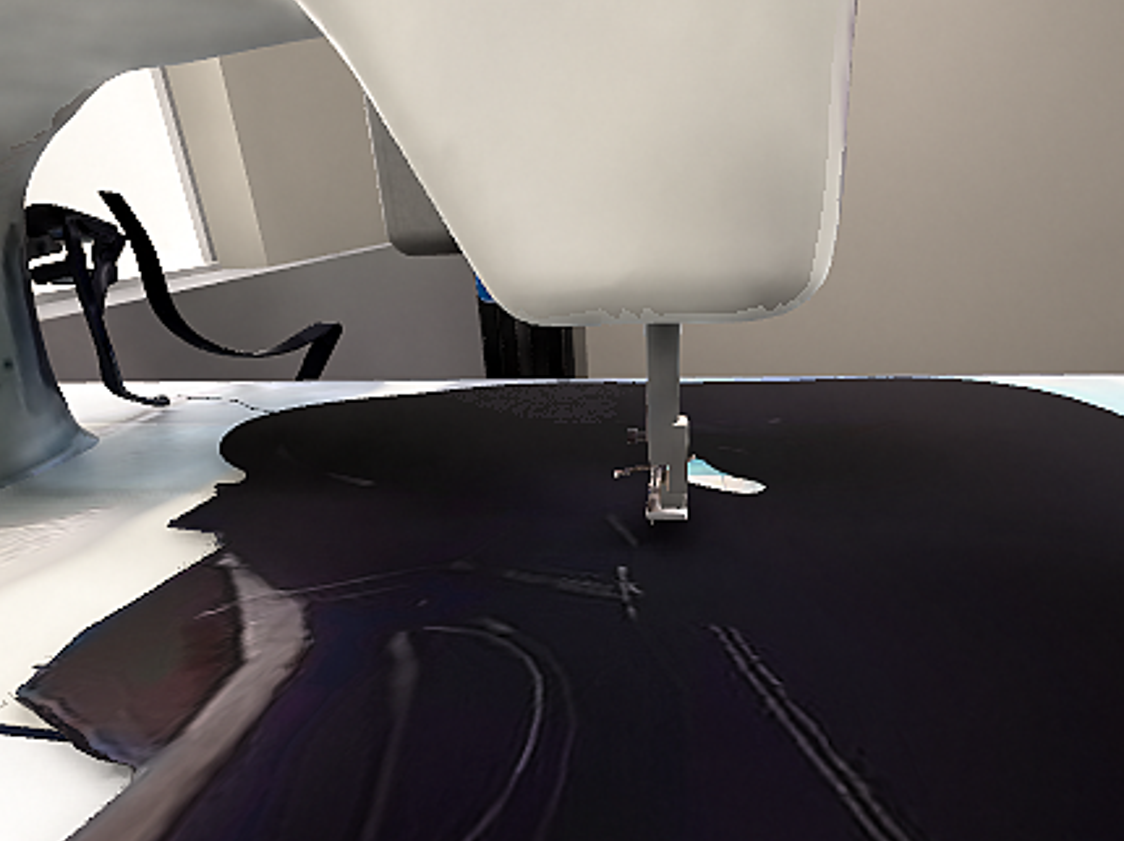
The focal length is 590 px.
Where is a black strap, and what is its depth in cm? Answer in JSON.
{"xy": [105, 233], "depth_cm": 24.5}
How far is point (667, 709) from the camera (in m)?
0.106
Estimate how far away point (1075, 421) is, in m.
0.229
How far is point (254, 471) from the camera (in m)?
0.227
